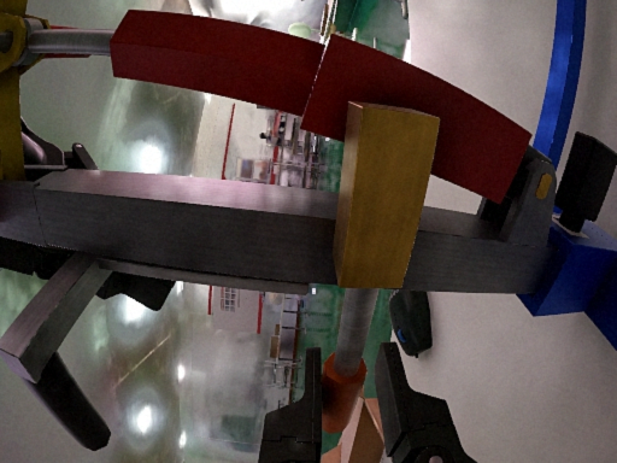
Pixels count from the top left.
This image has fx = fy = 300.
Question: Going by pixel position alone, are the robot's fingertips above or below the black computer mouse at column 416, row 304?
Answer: Below.

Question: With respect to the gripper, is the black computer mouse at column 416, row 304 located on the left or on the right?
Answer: right

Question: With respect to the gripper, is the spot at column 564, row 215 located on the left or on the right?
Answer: right

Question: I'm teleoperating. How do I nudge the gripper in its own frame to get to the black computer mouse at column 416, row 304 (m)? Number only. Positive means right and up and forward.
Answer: 0.107, -0.128, 0.172

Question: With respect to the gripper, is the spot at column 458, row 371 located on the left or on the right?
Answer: right

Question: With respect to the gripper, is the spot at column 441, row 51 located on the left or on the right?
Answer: right

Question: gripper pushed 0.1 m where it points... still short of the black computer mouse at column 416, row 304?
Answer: Yes.

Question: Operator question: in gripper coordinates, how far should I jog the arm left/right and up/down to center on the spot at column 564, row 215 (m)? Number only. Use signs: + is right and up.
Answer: 0.084, 0.057

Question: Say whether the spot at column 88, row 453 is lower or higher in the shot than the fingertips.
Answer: Lower.

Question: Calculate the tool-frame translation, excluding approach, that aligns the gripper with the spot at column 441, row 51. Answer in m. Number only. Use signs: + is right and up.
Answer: 0.160, 0.156

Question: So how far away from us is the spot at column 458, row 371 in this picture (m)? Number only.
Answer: 0.241

